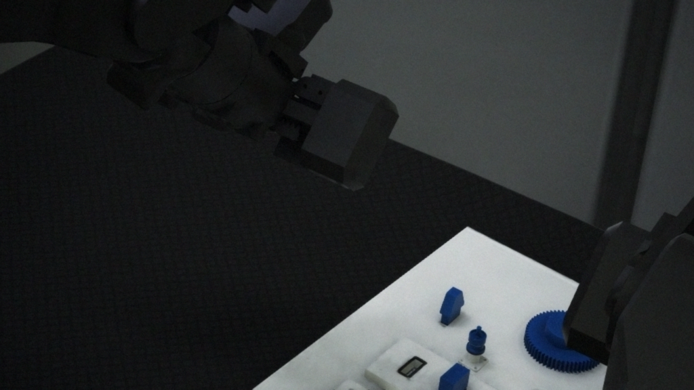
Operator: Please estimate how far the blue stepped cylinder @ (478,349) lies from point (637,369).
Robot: 653 millimeters
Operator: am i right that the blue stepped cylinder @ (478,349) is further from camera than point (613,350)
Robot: yes
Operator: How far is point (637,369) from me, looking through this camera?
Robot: 424 millimeters
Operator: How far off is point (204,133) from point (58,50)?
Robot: 198 millimeters
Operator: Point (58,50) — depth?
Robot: 1420 millimeters
